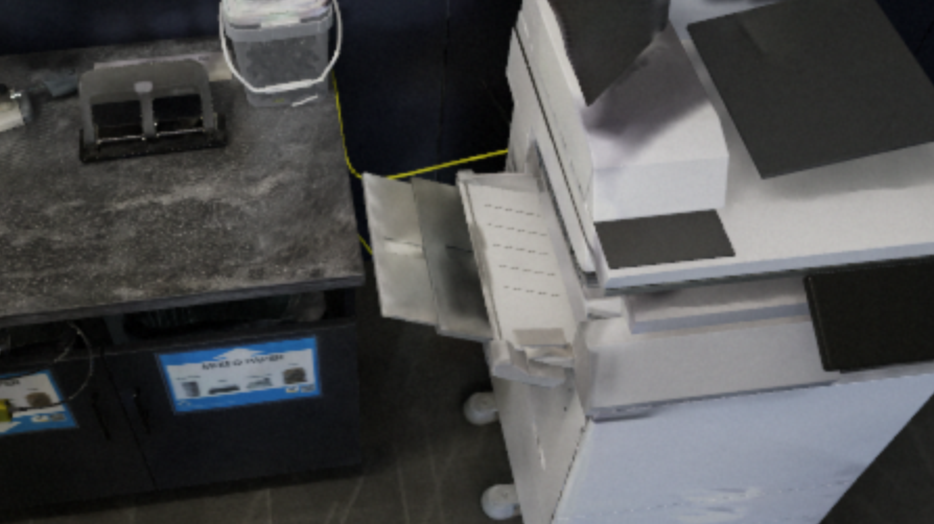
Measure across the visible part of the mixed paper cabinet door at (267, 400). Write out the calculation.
Real span: about 45.3 cm
Edge pixels: (130, 417), (359, 390)
Apparent span = sqrt((359 - 130)^2 + (417 - 390)^2) = 231 px
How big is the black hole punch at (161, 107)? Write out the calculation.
Real span: about 23.5 cm
Edge pixels: (81, 116), (212, 103)
Apparent span = sqrt((212 - 81)^2 + (116 - 103)^2) = 132 px
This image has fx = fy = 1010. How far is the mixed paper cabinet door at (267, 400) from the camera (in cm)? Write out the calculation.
Depth = focal length * real span / apparent span = 1010 * 45.3 / 231 = 198.1 cm
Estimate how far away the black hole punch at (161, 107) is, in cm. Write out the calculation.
Depth = focal length * real span / apparent span = 1010 * 23.5 / 132 = 179.8 cm
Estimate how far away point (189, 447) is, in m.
2.12
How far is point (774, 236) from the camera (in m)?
1.47
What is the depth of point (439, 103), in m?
2.32
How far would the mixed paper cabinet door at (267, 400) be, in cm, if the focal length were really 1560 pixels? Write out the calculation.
Depth = focal length * real span / apparent span = 1560 * 45.3 / 231 = 305.9 cm
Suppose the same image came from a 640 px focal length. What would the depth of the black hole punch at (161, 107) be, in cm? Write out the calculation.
Depth = focal length * real span / apparent span = 640 * 23.5 / 132 = 113.9 cm
